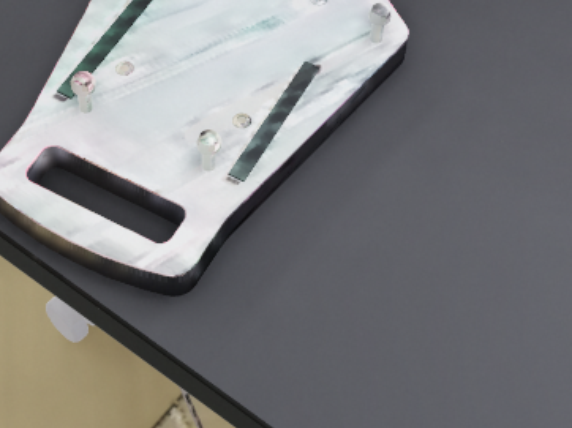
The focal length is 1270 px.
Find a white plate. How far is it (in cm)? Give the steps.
Location: (237, 75)
Opposite edges: (79, 21), (314, 152)
Size in the image = sqrt((314 - 79)^2 + (152 - 21)^2) = 269 px
Actual size ≈ 16.0 cm
Depth = focal length * actual size / size in the image = 1270 * 16.0 / 269 = 75.5 cm
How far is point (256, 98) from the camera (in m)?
0.717
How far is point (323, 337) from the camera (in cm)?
65.2
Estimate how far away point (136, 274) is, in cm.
64.9
